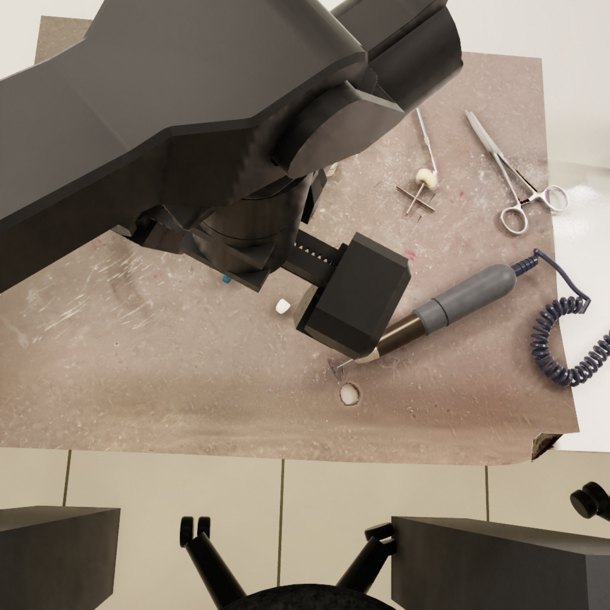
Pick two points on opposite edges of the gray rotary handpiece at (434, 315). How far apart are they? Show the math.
Actual size ~ 2.5 cm
Endpoints: (427, 301), (441, 328)
Apparent size = sqrt((441 - 427)**2 + (328 - 301)**2) = 30 px
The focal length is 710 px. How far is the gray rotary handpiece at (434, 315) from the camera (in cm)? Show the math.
Distance from the camera = focal length * actual size / apparent size = 710 * 2.5 / 30 = 59.2 cm
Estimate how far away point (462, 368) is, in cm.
59.1
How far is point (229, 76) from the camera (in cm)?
19.9
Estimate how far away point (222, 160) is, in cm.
20.8
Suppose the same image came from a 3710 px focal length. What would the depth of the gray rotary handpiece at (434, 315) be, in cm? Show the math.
Distance from the camera = focal length * actual size / apparent size = 3710 * 2.5 / 30 = 309.2 cm
